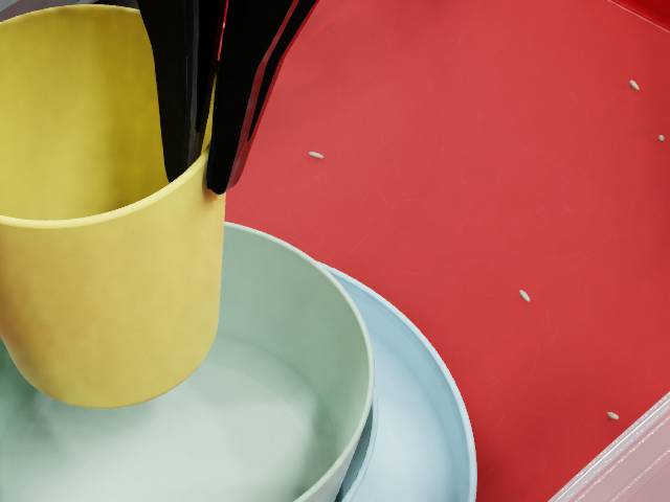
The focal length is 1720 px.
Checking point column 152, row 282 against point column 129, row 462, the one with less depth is point column 152, row 282.
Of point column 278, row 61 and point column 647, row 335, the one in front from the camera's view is point column 278, row 61.
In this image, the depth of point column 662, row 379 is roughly 547 millimetres.
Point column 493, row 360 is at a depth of 555 millimetres.
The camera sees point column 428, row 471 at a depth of 521 millimetres.
